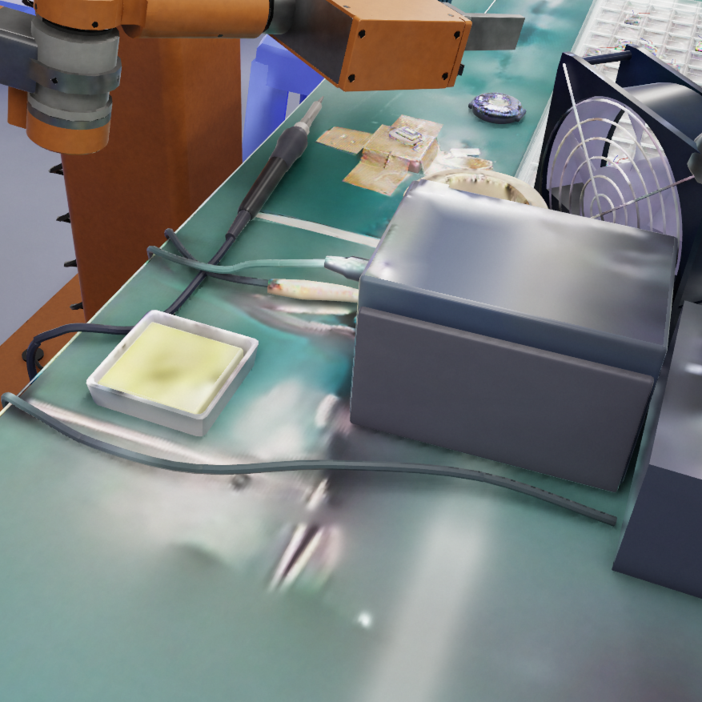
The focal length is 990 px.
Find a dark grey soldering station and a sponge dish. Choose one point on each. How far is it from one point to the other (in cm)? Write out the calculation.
Dark grey soldering station: pixel (457, 325), depth ≈ 49.9 cm
Sponge dish: pixel (126, 401), depth ≈ 54.4 cm
Offset in the image plane ≈ 18.4 cm
Depth offset = 54.4 - 49.9 = 4.5 cm
Distance = √(offset in the image plane² + depth offset²) = √(18.4² + 4.5²) = 18.9 cm
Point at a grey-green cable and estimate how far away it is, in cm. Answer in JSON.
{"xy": [290, 262], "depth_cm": 62.0}
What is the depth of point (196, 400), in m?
0.545
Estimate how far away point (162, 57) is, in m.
0.856
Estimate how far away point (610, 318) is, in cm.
48.8
